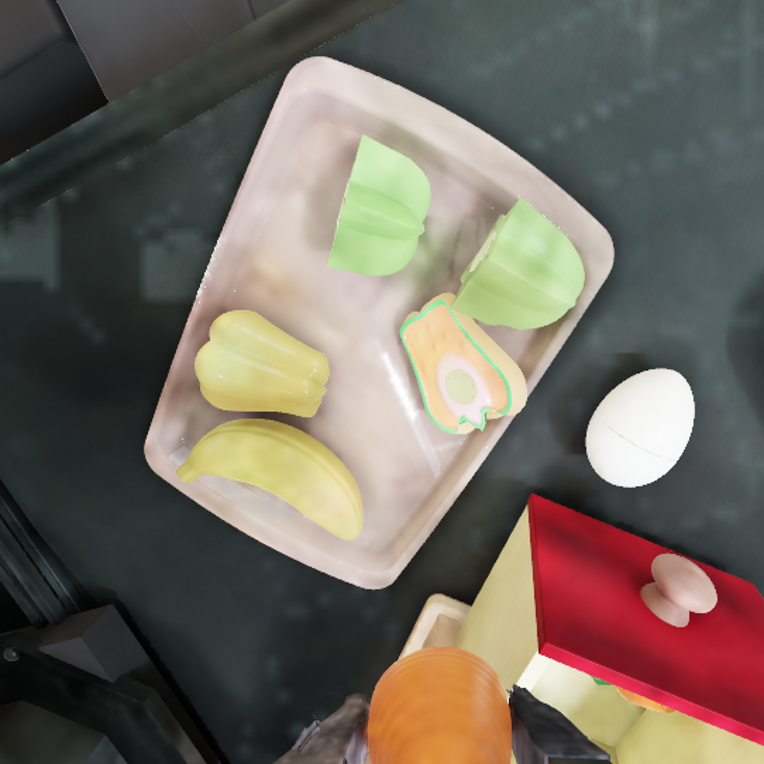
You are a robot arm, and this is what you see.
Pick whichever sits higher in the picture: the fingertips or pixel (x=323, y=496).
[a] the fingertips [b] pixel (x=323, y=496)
[b] pixel (x=323, y=496)
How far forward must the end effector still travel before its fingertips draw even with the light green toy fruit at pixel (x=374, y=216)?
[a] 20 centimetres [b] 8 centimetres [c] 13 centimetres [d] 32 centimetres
[b] 8 centimetres
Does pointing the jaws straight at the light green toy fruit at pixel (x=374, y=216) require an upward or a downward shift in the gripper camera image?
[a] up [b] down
[a] up
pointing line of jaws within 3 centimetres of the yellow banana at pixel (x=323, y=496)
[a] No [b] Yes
[a] No
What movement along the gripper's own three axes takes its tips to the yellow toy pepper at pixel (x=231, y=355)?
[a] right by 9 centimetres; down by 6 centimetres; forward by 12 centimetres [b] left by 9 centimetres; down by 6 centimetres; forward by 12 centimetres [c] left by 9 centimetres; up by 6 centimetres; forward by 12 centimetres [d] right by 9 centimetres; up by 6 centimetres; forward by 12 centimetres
[c] left by 9 centimetres; up by 6 centimetres; forward by 12 centimetres
